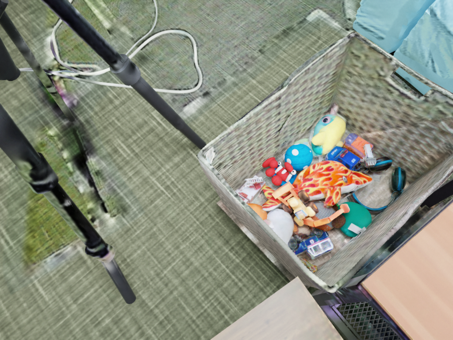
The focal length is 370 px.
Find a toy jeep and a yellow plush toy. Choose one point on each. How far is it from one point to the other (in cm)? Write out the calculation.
Toy jeep: at (314, 243), depth ≈ 97.5 cm
Yellow plush toy: at (333, 131), depth ≈ 106.6 cm
Difference in the image plane ≈ 31.7 cm
Depth difference = 106.6 - 97.5 = 9.1 cm
Distance = √(difference in the image plane² + depth difference²) = √(31.7² + 9.1²) = 33.0 cm
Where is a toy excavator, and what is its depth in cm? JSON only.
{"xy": [298, 218], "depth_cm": 95.4}
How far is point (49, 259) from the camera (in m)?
1.06
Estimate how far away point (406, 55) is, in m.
1.09
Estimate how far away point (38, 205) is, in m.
1.14
